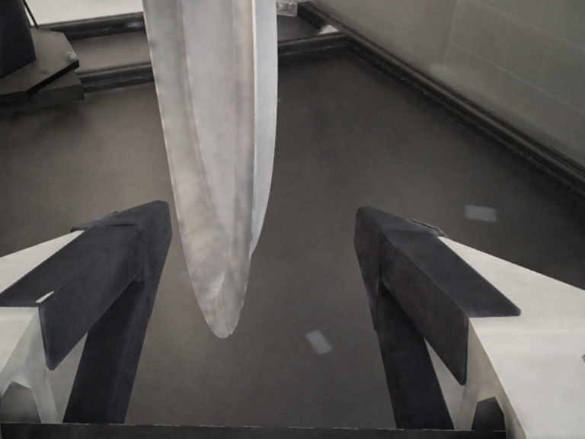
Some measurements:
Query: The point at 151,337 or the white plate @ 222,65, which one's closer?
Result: The white plate @ 222,65
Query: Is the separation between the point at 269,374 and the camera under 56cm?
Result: Yes
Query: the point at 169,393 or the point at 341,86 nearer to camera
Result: The point at 169,393
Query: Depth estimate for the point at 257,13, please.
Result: About 17.8cm
